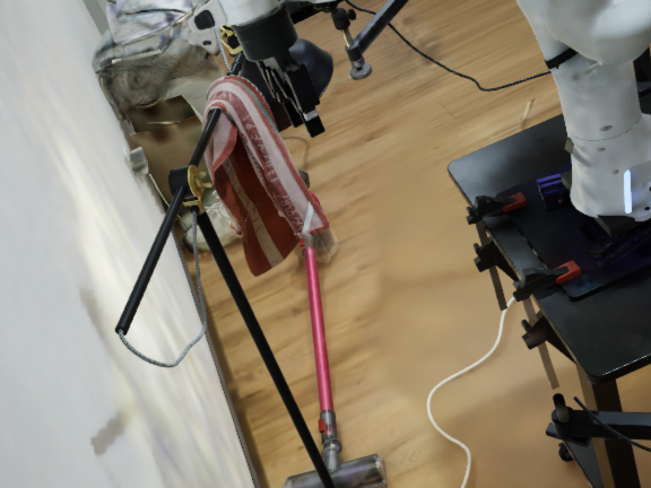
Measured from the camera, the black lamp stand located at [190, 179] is 1.38 metres away.
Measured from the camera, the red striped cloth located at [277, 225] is 1.77 metres away.
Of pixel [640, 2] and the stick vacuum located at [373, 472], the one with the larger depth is the stick vacuum located at [373, 472].
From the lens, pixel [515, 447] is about 2.38 metres away.
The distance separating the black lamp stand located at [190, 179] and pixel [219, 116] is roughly 0.20 metres.
